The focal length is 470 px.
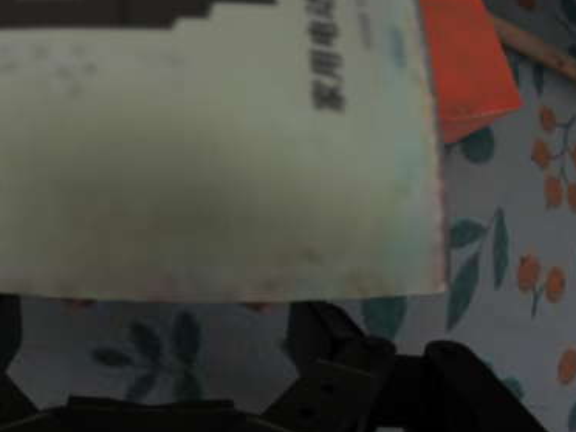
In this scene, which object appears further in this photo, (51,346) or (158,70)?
(51,346)

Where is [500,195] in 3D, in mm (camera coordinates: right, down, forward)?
(139, -10, 289)

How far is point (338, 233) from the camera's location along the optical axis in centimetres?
12.4

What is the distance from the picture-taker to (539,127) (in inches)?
12.09

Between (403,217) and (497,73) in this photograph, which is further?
(497,73)

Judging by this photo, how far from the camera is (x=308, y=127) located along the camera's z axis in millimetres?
125

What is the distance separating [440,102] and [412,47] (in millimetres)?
70

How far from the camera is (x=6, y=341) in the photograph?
4.50 inches

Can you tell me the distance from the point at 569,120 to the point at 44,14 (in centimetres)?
35.4

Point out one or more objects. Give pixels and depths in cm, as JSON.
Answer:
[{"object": "wooden rod", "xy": [531, 51], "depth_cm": 30.0}]

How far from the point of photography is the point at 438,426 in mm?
106

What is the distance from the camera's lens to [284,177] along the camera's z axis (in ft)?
0.40

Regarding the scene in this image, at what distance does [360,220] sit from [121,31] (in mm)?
81

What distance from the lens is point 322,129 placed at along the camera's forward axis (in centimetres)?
12.6

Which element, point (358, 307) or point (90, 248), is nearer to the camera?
point (90, 248)

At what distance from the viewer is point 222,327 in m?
0.23

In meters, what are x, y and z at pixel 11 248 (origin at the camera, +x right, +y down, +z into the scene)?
(-0.066, 0.009, 0.100)

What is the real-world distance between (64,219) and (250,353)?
15.1 centimetres
